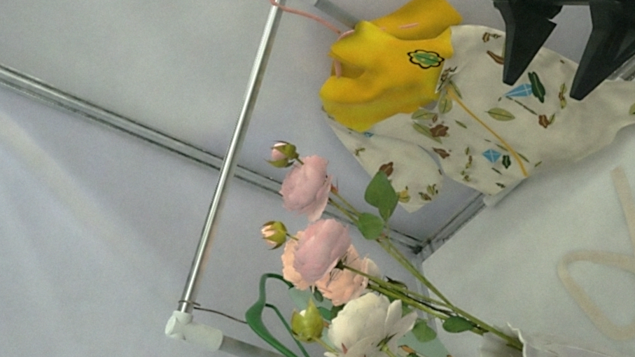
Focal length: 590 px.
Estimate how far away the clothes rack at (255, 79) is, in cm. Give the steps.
True span ≈ 38.7 cm
Opposite edges: (187, 300), (276, 6)
Span in the image = sqrt((276 - 187)^2 + (300 - 6)^2) = 307 px
Distance from the camera = focal length * true span / span in the image = 590 * 38.7 / 307 = 74.4 cm
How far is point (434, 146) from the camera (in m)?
1.003
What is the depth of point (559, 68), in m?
0.860
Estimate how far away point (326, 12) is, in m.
0.816
